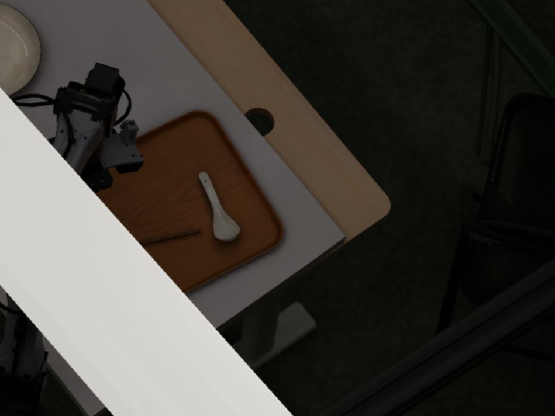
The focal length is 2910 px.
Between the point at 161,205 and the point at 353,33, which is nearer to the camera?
the point at 161,205

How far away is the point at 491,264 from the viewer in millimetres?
4740

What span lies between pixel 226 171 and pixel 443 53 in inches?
37.10

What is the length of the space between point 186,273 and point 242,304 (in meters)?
0.098

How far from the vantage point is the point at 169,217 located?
4.491m

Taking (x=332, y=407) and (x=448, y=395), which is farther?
(x=448, y=395)

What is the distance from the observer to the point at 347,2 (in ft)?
17.690

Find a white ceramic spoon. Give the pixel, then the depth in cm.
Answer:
(222,229), 448.5 cm

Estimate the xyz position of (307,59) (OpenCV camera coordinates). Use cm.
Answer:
(5.5, -27.2, 533.6)

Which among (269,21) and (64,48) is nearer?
(64,48)

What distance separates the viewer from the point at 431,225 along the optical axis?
5212 mm

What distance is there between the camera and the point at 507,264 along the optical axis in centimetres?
473.9

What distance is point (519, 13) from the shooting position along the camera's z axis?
5.405 meters

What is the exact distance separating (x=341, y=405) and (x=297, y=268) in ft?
5.433

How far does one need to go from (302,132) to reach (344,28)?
31.78 inches

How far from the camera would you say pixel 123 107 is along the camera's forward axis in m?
4.565

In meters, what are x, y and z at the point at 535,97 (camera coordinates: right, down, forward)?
(0.428, -0.183, 4.838)

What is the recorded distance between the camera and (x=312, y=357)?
509.0 cm
